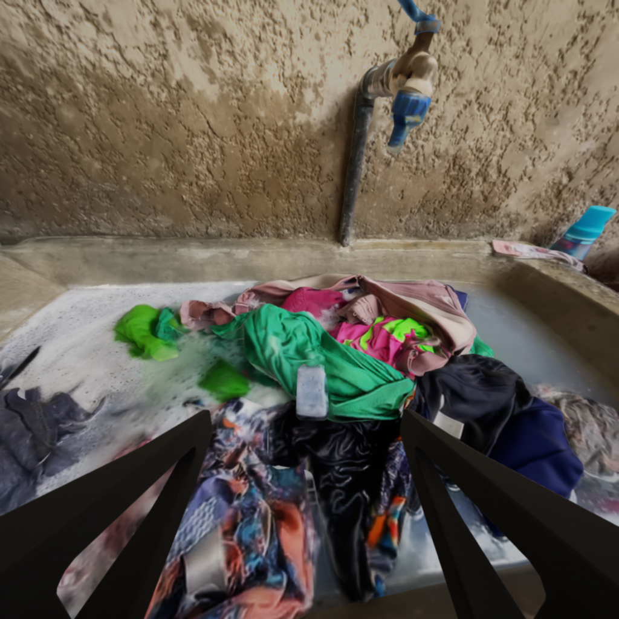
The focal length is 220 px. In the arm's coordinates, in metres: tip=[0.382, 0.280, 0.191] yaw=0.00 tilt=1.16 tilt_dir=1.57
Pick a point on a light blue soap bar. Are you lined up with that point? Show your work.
Light blue soap bar: at (312, 380)
Where the gripper would land if lowered vertically: (305, 493)
Gap right in the image ≈ 0.005 m
Gap up in the image ≈ 0.090 m
Image right, in the arm's axes = (cos(yaw), sin(yaw)) = (cos(0.00), sin(0.00)) = (1.000, 0.000)
Image up, in the arm's axes = (-sin(yaw), cos(yaw)) = (0.000, 1.000)
Move = gap right × image right + gap up × image up = 0.005 × (1.000, 0.000) + 0.090 × (0.000, 1.000) = (0.005, 0.090) m
Target = tip + move = (0.382, 0.280) + (0.005, 0.090) = (0.387, 0.370) m
Distance to move = √(0.005² + 0.090²) = 0.090 m
Lined up (within 0.02 m)? 0.090 ≥ 0.02, so no
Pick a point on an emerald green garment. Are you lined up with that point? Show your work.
Emerald green garment: at (373, 384)
Where the gripper would land if lowered vertically: (305, 493)
Gap right in the image ≈ 0.073 m
Gap up in the image ≈ 0.091 m
Image right, in the arm's axes = (cos(yaw), sin(yaw)) = (cos(0.00), sin(0.00)) = (1.000, 0.000)
Image up, in the arm's axes = (-sin(yaw), cos(yaw)) = (0.000, 1.000)
Move = gap right × image right + gap up × image up = 0.073 × (1.000, 0.000) + 0.091 × (0.000, 1.000) = (0.073, 0.091) m
Target = tip + move = (0.382, 0.280) + (0.073, 0.091) = (0.455, 0.371) m
Distance to move = √(0.073² + 0.091²) = 0.117 m
Lined up (within 0.02 m)? 0.117 ≥ 0.02, so no
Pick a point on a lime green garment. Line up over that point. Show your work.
Lime green garment: at (152, 343)
Where the gripper would land if lowered vertically: (305, 493)
Gap right in the image ≈ -0.242 m
Gap up in the image ≈ 0.173 m
Image right, in the arm's axes = (cos(yaw), sin(yaw)) = (cos(0.00), sin(0.00)) = (1.000, 0.000)
Image up, in the arm's axes = (-sin(yaw), cos(yaw)) = (0.000, 1.000)
Move = gap right × image right + gap up × image up = -0.242 × (1.000, 0.000) + 0.173 × (0.000, 1.000) = (-0.242, 0.173) m
Target = tip + move = (0.382, 0.280) + (-0.242, 0.173) = (0.140, 0.453) m
Distance to move = √((-0.242)² + 0.173²) = 0.297 m
Lined up before moving (within 0.02 m)? 0.297 ≥ 0.02, so no
